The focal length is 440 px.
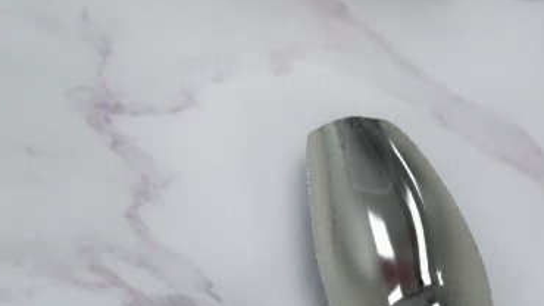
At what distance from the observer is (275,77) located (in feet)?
1.014

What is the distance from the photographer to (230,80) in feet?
1.009

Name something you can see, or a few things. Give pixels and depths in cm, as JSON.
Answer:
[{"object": "shiny metal scoop", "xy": [384, 284], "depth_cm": 28.1}]

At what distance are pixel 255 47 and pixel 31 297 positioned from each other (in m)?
0.207

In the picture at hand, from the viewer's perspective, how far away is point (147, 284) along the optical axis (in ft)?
0.930

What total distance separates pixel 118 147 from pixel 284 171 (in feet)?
0.339

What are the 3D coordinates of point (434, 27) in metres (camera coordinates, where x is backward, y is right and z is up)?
(-0.320, 0.121, 0.092)

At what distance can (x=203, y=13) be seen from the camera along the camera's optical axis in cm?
31.4

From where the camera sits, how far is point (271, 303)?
0.929ft

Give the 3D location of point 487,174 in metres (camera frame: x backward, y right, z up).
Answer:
(-0.303, 0.162, -0.015)

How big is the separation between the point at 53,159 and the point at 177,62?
95 mm

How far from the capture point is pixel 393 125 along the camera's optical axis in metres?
0.256

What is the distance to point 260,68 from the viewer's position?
1.016ft

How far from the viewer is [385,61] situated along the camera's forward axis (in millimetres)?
314
